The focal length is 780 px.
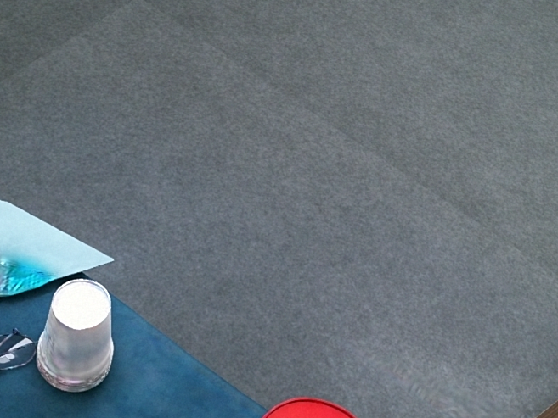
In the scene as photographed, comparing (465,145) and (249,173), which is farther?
(465,145)

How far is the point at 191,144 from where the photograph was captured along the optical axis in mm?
2062

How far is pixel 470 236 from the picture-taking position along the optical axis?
2.117 m

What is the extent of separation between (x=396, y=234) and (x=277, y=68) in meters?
0.641

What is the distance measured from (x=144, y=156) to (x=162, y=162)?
48 millimetres

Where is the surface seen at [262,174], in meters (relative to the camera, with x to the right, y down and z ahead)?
(-0.042, -0.092, 2.062)

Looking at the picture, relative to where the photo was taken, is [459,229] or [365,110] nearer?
[459,229]

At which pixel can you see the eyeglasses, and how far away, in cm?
(6, 345), 80.6 cm

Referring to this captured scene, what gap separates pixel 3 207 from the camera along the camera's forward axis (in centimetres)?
89.8

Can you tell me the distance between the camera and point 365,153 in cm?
220.8

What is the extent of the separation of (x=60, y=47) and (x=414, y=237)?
3.593 ft

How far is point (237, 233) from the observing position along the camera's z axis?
1924 millimetres

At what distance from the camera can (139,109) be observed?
6.860 feet

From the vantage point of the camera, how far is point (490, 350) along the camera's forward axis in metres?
1.903

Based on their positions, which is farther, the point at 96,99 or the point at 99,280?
the point at 96,99

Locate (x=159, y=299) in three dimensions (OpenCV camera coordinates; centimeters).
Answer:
(-26.8, 20.4, 175.7)

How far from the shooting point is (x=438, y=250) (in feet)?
6.745

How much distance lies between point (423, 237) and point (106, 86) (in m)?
0.939
